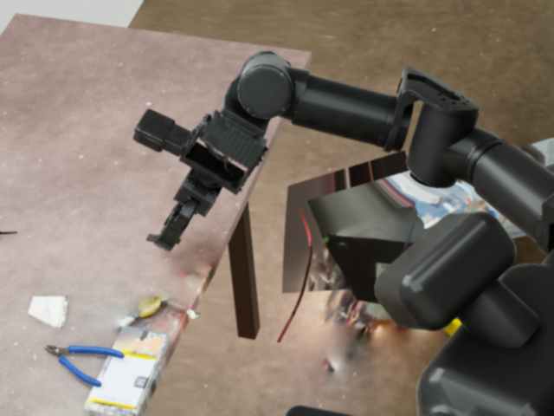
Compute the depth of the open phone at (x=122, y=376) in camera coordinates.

2.11 m

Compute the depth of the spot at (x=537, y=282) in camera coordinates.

1.72 m

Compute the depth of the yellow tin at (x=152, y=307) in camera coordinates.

2.20 m

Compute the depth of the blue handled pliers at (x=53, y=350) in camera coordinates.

2.16 m

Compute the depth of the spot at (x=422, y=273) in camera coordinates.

1.62 m

